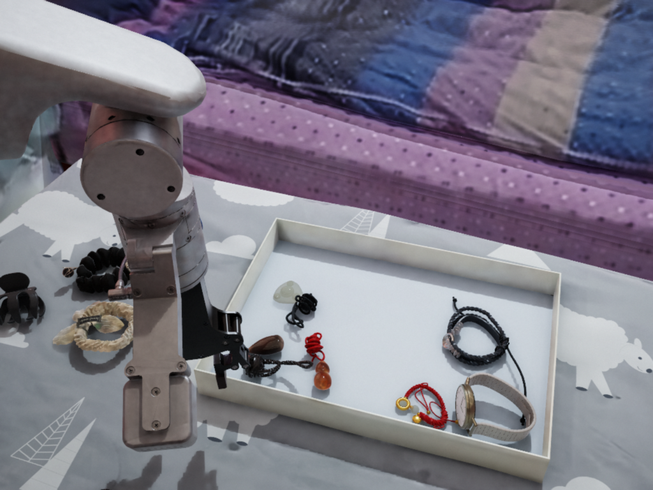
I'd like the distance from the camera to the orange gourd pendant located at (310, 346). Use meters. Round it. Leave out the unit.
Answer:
0.71
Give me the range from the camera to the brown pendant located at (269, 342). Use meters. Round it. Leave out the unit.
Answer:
0.71
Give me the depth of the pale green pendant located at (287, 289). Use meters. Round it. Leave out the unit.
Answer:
0.77
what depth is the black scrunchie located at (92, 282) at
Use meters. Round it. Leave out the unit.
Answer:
0.78
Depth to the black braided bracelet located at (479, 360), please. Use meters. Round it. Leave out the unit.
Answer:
0.71
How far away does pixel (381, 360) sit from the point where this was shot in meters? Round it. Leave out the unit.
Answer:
0.71
